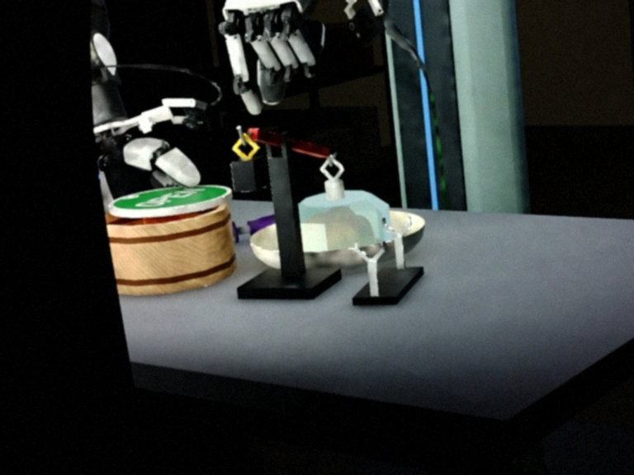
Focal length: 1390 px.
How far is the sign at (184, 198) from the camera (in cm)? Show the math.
Physical size ≈ 13.6 cm
Opposite edges: (108, 209), (231, 193)
Size in the image = √((231 − 108)² + (209 − 193)²) = 124 px
Distance = focal length × physical size / size in the image = 1390 × 13.6 / 124 = 152.5 cm
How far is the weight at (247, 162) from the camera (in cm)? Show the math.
Physical size ≈ 3.2 cm
Opposite edges: (231, 164), (264, 160)
Size in the image = √((264 − 231)² + (164 − 160)²) = 33 px
Distance = focal length × physical size / size in the image = 1390 × 3.2 / 33 = 134.8 cm
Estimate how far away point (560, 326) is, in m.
1.201
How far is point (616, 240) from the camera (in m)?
1.479
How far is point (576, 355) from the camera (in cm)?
112.3
